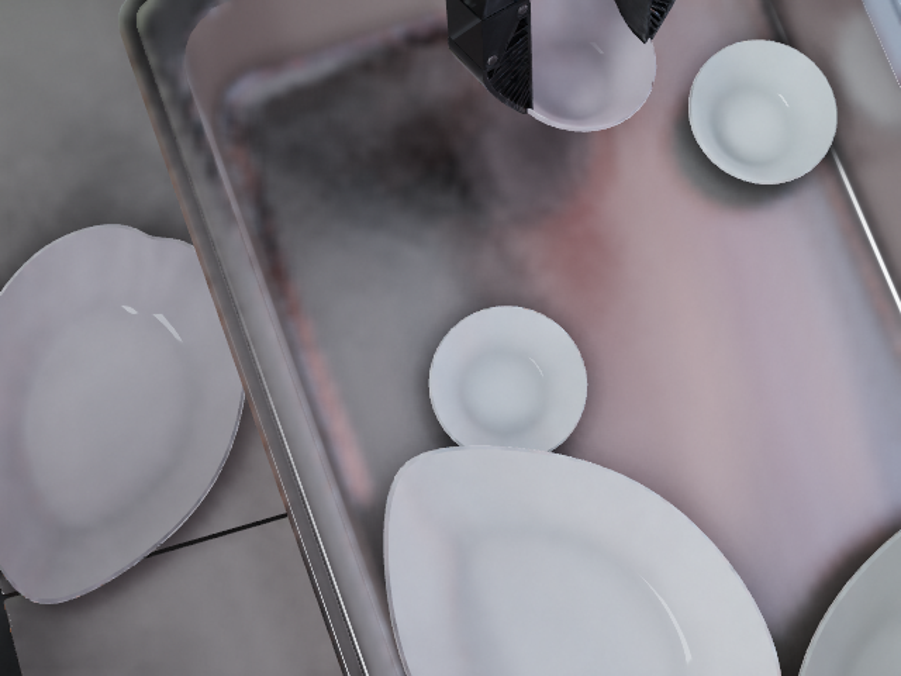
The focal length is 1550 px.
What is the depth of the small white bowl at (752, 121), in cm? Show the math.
Physical size ~ 7.1 cm
Edge pixels: (709, 58), (816, 165)
Size in the image = sqrt((816 - 709)**2 + (165 - 58)**2) = 151 px
Depth = focal length * physical size / size in the image = 1550 * 7.1 / 151 = 72.9 cm
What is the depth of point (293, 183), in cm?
72.6
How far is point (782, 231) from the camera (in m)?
0.740
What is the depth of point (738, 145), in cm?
74.3
